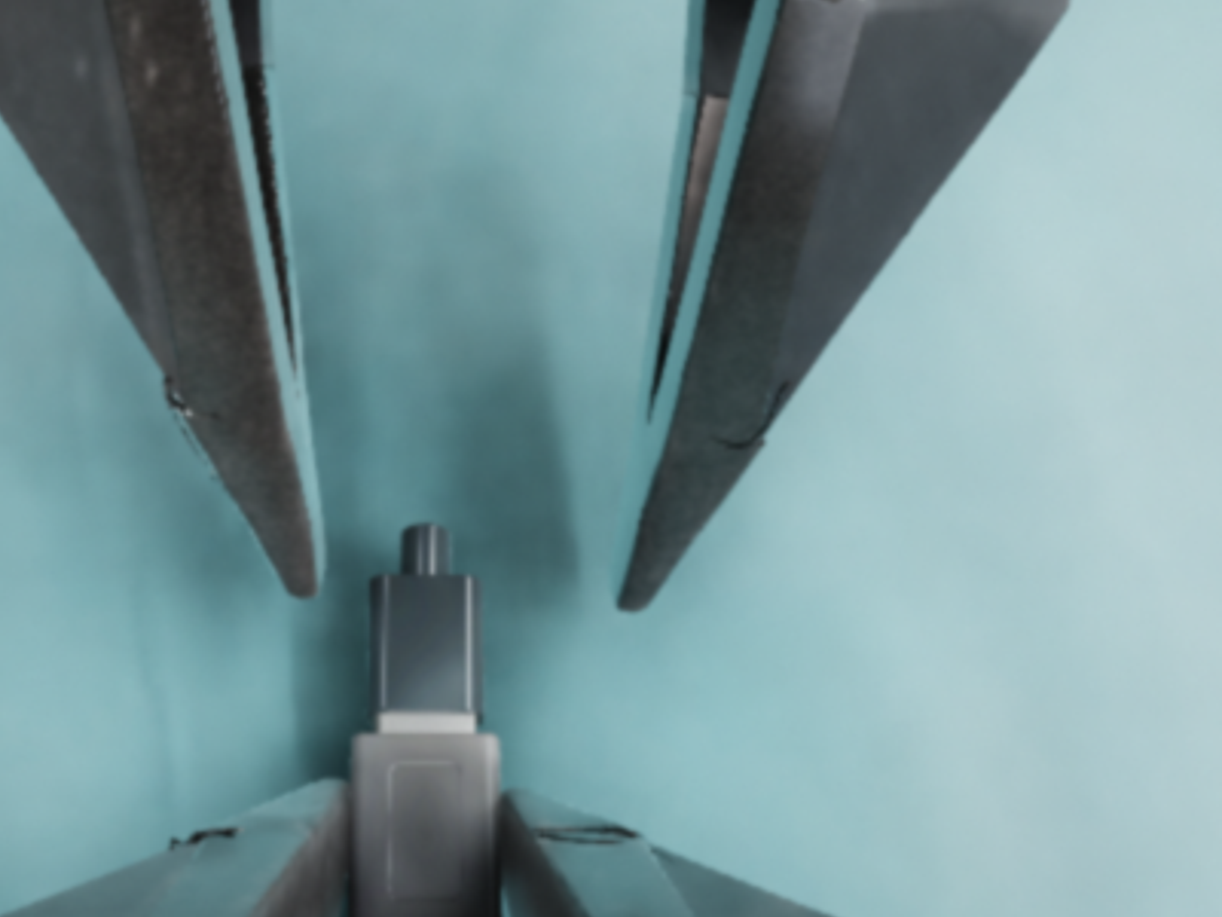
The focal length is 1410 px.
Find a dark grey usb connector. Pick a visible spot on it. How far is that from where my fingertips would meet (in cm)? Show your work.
Where the fingertips would meet: pixel (425, 826), depth ≈ 16.3 cm
Dark grey usb connector: pixel (435, 869), depth ≈ 15.8 cm
Forward = object depth - fingertip depth = 15.8 - 16.3 = -0.5 cm
Right of the fingertips ≈ 0.1 cm
Down from the fingertips ≈ 0.4 cm
Total distance = √(forward² + right² + down²) = √((-0.5)² + 0.1² + 0.4²) = 0.6 cm
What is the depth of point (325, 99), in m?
0.219
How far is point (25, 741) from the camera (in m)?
0.179
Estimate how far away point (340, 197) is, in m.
0.212
